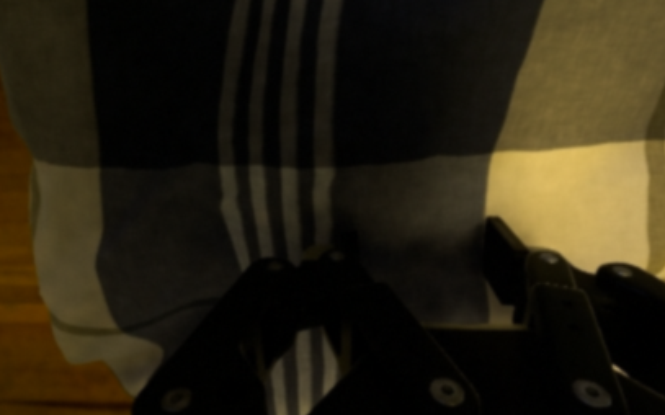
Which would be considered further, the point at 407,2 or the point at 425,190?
the point at 425,190

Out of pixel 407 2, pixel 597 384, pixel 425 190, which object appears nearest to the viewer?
pixel 597 384

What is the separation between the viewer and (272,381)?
18.0 cm

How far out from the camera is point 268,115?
0.125m

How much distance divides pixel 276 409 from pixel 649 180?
0.192 metres

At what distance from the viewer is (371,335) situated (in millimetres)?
83

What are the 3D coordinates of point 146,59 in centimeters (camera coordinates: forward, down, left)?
(14.8, -5.5, 6.9)

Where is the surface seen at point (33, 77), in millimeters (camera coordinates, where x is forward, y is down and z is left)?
(160, -52, 120)

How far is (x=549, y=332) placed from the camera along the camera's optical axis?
0.267 feet

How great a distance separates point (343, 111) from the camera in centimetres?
12.5

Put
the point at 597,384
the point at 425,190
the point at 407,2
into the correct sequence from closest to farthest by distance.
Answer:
the point at 597,384
the point at 407,2
the point at 425,190

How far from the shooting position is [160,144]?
0.149m

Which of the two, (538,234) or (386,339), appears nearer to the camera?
(386,339)

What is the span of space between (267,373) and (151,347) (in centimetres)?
12.7

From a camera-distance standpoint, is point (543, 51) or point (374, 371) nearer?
point (374, 371)

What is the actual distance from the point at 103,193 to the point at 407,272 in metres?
0.125

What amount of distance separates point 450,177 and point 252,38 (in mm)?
84

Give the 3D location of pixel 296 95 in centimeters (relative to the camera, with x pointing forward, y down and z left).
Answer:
(12.3, -3.5, 1.1)

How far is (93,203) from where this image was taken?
0.160 metres

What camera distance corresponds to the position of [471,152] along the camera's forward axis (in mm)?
141

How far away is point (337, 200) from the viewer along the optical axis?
0.442ft

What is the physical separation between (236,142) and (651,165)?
0.166m

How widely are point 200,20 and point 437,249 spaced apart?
120mm
